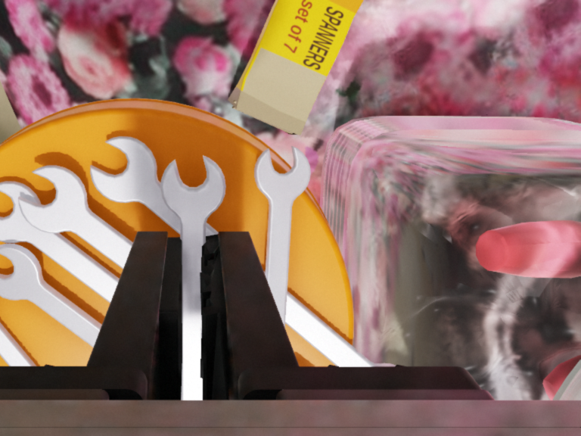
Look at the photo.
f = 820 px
Is the robot's tool lined up with the silver spanner seen at (75, 213), allowing 0.05 m of error?

yes

How long is a straight line from the fingertips to the cardboard box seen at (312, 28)? Roughly is fine.

0.24 m

How far should I advance the hand so its fingertips are level with the silver spanner seen at (75, 213)? Roughly is fine.

0.02 m

